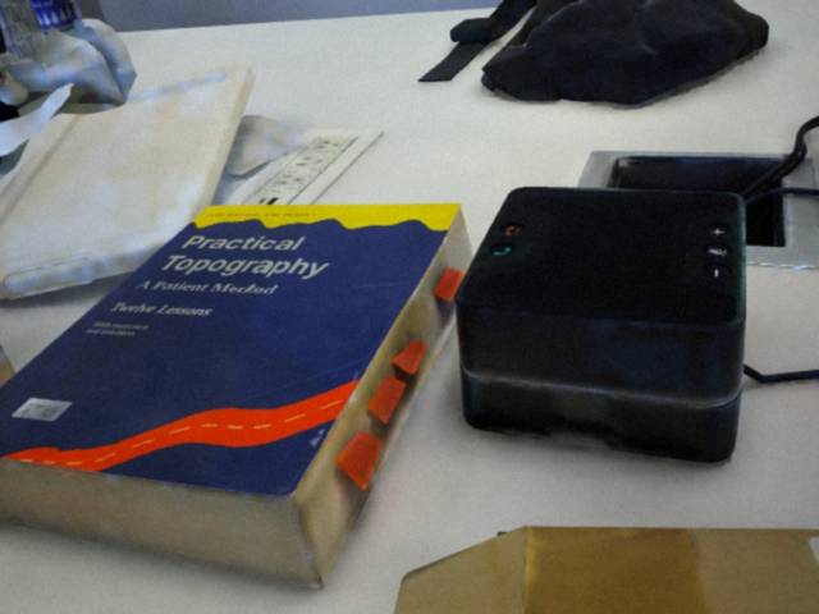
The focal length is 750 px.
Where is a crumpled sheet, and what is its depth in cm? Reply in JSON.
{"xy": [90, 85], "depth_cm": 42.2}
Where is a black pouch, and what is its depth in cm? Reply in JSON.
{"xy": [698, 32], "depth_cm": 68.4}
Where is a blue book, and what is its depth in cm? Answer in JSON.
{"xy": [109, 432], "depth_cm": 32.2}
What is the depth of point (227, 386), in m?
0.337
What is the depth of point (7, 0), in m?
1.173
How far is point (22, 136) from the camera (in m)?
0.382
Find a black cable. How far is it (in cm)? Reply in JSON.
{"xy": [806, 375], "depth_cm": 35.3}
